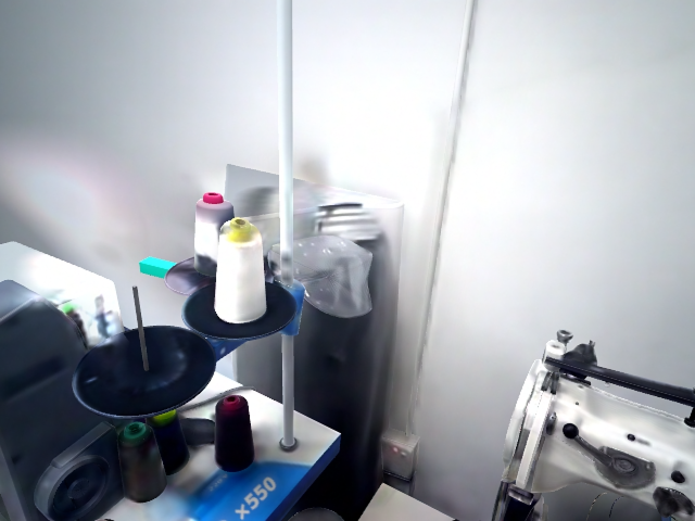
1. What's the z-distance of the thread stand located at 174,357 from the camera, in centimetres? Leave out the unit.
52.6
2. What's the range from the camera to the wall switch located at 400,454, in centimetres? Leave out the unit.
126.1
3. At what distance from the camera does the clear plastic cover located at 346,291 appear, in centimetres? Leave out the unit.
87.3
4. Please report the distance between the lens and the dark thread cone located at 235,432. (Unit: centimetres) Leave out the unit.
75.7
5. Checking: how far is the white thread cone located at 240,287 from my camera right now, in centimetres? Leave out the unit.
58.3
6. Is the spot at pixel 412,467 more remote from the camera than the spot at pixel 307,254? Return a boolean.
True
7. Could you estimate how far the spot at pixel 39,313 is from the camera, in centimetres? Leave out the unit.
56.9
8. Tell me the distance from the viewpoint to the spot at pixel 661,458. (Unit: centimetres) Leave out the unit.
48.6
